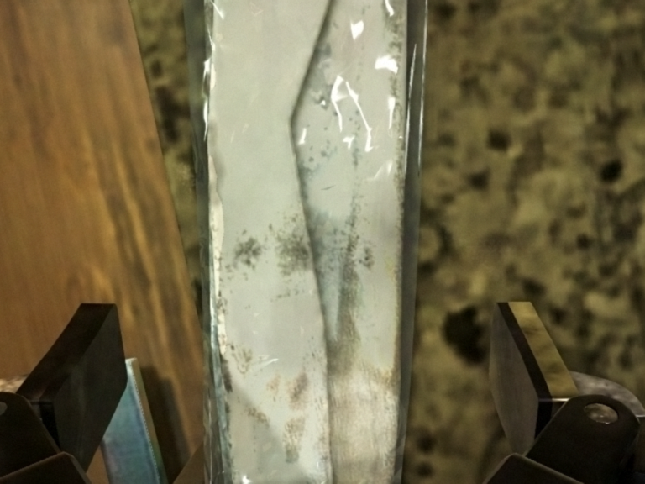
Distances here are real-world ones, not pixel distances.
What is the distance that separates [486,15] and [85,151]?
969mm

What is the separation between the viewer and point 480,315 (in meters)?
0.173

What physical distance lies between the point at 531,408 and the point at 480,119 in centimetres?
7.7

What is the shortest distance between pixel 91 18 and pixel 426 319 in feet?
3.281

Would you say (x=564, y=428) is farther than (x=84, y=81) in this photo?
No

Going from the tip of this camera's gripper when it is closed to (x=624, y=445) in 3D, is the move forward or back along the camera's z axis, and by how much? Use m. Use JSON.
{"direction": "back", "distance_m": 0.065}

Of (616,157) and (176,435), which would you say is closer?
(616,157)

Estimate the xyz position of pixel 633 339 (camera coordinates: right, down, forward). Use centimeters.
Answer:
(7.7, 2.4, 17.0)

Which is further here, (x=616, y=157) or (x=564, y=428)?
(x=616, y=157)

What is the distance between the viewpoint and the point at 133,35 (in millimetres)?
1032

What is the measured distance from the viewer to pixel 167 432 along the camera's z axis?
106.8 cm

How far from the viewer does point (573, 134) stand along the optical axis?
0.168m

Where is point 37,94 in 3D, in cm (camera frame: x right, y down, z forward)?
(-42.7, -22.1, 104.7)

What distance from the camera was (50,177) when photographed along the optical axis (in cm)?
105.4

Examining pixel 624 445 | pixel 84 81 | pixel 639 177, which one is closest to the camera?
pixel 624 445

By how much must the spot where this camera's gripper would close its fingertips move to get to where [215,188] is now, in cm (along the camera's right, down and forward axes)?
(-2.3, -3.1, 0.3)

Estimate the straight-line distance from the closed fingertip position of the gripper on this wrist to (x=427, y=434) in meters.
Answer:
0.044

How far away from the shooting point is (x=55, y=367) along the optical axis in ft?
0.413

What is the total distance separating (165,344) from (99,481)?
24.2cm

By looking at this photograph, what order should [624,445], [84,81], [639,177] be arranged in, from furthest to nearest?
[84,81]
[639,177]
[624,445]

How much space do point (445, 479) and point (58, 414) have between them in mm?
100

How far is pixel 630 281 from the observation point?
6.68 inches

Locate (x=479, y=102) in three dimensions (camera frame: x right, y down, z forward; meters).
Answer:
(0.039, -0.034, 0.169)

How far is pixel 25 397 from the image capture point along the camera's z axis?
0.117 m

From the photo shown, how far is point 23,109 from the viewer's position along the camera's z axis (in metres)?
1.050

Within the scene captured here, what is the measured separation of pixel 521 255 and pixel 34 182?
101.4cm

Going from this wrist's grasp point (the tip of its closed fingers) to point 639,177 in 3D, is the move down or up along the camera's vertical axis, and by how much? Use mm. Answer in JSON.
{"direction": "up", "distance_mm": 33}
